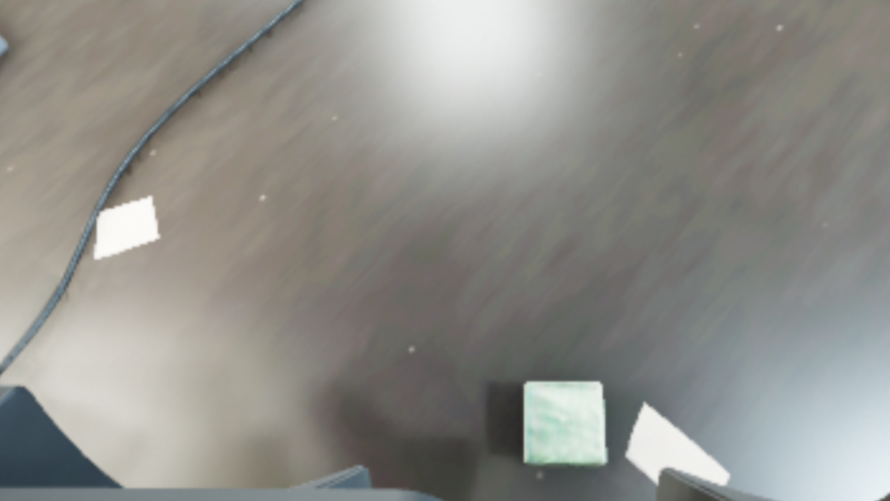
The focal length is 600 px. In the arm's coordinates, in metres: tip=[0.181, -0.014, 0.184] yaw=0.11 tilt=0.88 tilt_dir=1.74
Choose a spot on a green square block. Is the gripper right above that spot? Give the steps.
Green square block: at (578, 405)
Spot straight below the gripper: (533, 480)
Gap right in the image: about 0.019 m
Gap up in the image: about 0.026 m
Image right, in the arm's axes = (cos(yaw), sin(yaw)) = (cos(0.11), sin(0.11)) = (0.994, 0.110)
Image up, in the arm's axes = (-sin(yaw), cos(yaw)) = (-0.110, 0.994)
Move = gap right * image right + gap up * image up = 0.019 * (0.994, 0.110) + 0.026 * (-0.110, 0.994) = (0.016, 0.028) m
Target = tip + move = (0.181, -0.014) + (0.016, 0.028) = (0.197, 0.014) m
Distance to move = sqrt(0.016^2 + 0.028^2) = 0.032 m
Lined up (within 0.02 m)? 0.032 >= 0.02, so no
